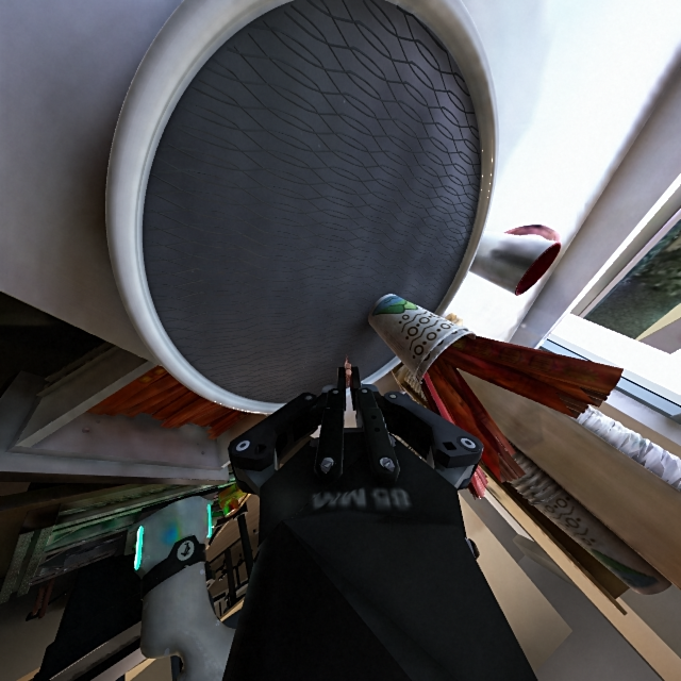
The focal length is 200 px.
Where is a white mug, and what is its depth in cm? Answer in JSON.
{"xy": [519, 254], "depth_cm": 31.0}
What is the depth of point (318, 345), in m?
0.29
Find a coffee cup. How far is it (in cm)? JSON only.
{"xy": [424, 328], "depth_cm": 23.2}
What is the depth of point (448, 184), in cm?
23.6
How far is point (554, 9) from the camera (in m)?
0.20
